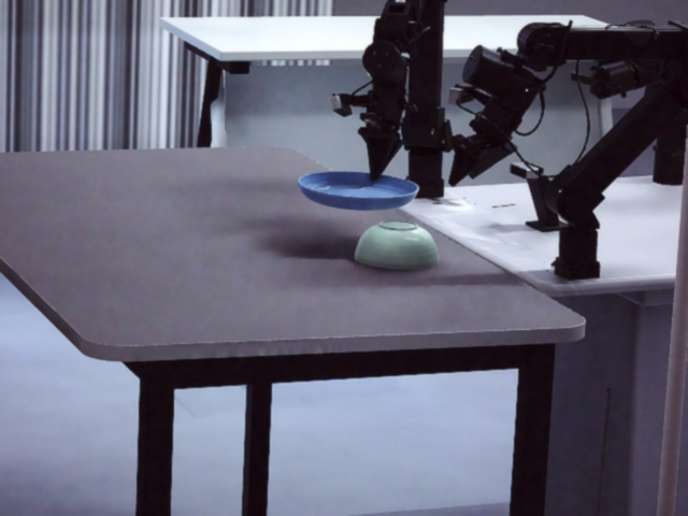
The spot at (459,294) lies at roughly three hundred eighty centimetres from the camera.
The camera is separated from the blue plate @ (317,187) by four hundred twelve centimetres.
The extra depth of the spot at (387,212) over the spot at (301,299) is sixty-three centimetres.
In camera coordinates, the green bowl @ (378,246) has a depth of three hundred ninety-four centimetres.
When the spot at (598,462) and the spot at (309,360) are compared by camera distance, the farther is the spot at (598,462).
